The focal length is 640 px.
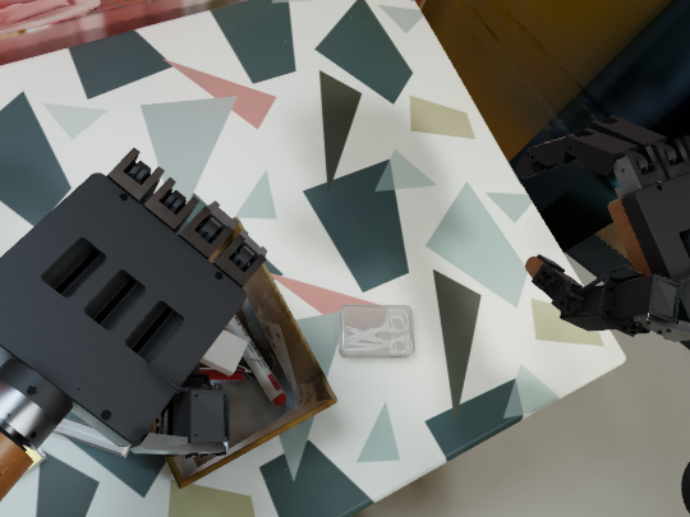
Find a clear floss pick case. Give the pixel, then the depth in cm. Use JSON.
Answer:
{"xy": [372, 333], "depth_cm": 69.3}

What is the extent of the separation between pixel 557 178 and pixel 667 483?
634 mm

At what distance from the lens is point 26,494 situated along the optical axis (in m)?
0.588

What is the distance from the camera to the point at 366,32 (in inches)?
33.39

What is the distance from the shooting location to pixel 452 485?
1.170 meters

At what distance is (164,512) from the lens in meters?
0.610

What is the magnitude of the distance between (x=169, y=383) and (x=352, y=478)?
0.345m

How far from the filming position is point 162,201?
1.419 feet

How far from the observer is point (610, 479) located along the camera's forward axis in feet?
4.081

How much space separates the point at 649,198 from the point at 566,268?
30.4 centimetres

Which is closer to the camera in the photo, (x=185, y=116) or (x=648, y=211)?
(x=648, y=211)

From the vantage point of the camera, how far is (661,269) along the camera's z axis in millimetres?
488

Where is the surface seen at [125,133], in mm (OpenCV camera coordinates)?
(-253, -145, 731)

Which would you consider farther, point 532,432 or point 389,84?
point 532,432

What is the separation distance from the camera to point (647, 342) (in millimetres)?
1363

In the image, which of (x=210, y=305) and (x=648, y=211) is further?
(x=648, y=211)

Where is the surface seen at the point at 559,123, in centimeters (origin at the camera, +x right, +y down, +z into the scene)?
(37.5, -23.8, 112.8)

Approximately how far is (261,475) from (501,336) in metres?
0.311
